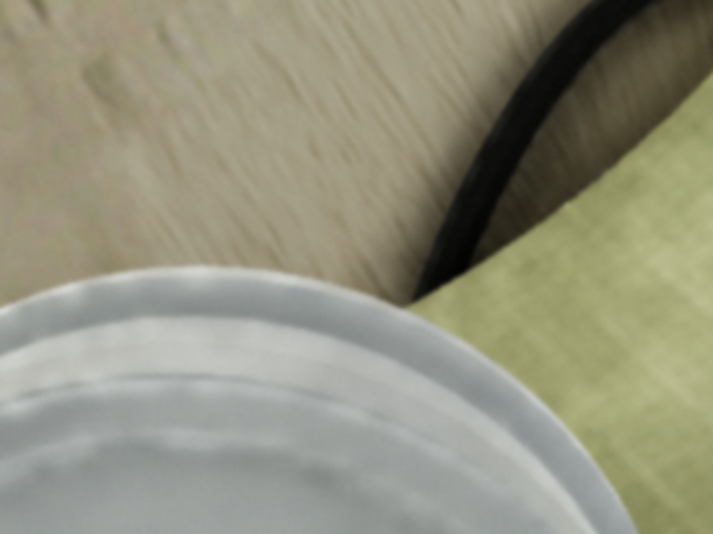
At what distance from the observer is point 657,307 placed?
0.201 meters

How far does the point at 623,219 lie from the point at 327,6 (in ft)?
0.171

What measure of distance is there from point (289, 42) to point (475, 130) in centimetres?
3.0

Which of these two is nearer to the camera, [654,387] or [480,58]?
[654,387]

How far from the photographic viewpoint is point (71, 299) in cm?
12.4

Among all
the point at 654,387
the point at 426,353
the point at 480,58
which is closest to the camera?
the point at 426,353

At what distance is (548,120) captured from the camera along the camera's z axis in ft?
0.732

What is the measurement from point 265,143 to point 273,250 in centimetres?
1.5

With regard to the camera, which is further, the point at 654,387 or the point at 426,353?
the point at 654,387

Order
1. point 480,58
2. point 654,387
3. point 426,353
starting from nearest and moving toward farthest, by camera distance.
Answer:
point 426,353, point 654,387, point 480,58

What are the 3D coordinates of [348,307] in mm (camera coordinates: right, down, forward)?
(-1, 3, 124)

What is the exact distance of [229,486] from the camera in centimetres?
11.0

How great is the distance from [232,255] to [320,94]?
1.03 inches

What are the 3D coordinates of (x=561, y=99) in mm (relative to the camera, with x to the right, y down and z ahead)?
(29, -24, 223)

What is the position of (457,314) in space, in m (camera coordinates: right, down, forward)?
(0.014, 0.007, 0.211)

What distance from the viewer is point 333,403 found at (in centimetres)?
10.7

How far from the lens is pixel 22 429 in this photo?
0.107 metres

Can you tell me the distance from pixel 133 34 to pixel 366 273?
47 mm

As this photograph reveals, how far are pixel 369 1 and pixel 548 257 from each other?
0.151 feet

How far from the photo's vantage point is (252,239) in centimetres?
22.0

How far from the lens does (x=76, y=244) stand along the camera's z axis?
21.6 centimetres

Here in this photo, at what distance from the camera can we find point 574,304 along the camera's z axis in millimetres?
205
